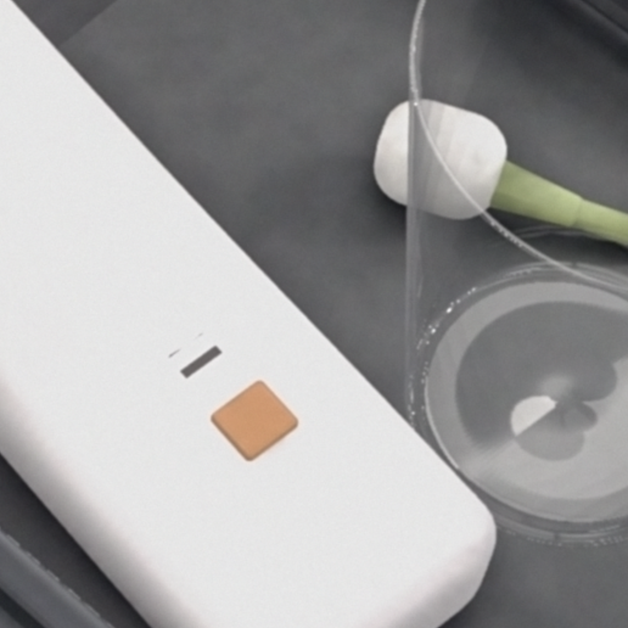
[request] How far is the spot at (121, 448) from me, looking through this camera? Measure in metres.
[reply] 0.407
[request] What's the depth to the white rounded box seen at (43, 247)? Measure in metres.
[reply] 0.423
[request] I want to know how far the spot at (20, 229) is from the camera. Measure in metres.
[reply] 0.424
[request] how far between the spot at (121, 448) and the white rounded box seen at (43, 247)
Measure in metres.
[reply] 0.038
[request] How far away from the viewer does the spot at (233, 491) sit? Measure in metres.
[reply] 0.406
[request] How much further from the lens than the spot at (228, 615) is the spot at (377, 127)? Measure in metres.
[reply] 0.082
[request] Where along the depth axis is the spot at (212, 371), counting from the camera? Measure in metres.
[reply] 0.416
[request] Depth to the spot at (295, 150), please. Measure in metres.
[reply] 0.474
